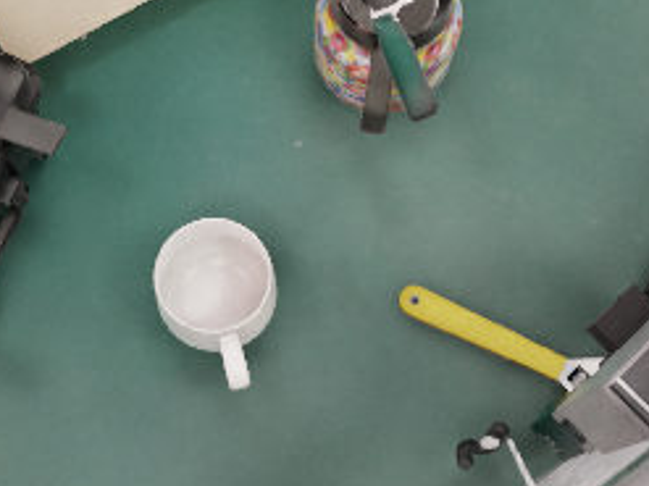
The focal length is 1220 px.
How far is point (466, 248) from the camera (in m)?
1.00
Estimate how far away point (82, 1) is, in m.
0.99
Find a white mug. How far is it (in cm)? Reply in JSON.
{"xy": [193, 271], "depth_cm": 98.1}
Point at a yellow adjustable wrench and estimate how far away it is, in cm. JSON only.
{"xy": [416, 300], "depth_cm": 97.7}
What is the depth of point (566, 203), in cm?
101.2
